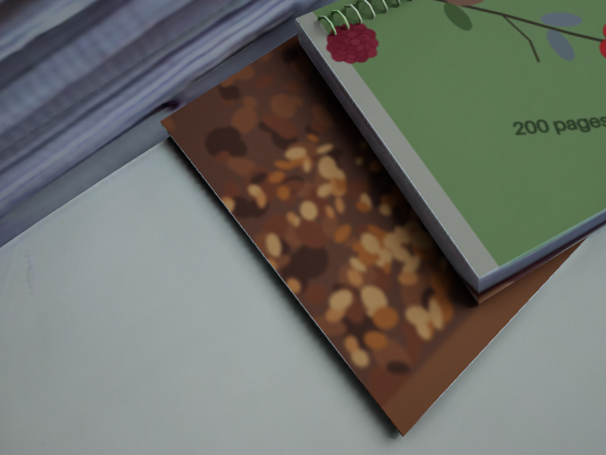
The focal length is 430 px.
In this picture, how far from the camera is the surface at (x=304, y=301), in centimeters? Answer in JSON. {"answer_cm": 24.7}
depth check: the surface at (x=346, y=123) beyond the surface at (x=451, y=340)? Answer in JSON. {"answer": true}
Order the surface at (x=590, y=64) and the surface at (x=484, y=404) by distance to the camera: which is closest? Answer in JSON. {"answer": "surface at (x=484, y=404)"}
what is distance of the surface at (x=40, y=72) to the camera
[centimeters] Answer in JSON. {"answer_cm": 22.1}
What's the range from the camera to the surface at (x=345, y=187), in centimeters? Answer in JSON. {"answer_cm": 27.0}
